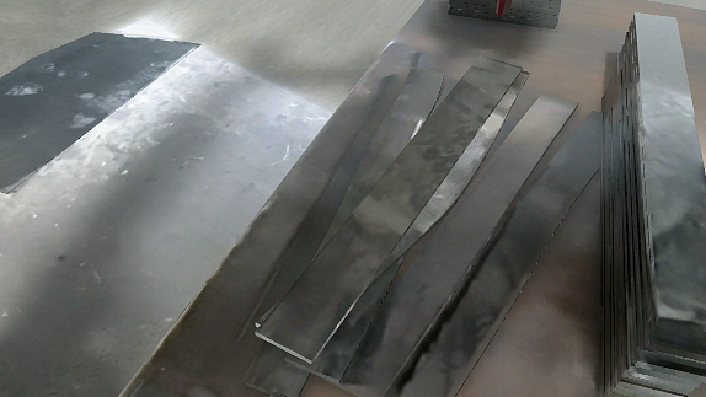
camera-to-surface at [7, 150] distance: 74.4 inches
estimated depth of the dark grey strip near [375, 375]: 21.2 inches
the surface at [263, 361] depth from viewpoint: 21.7 inches
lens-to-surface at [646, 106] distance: 24.7 inches
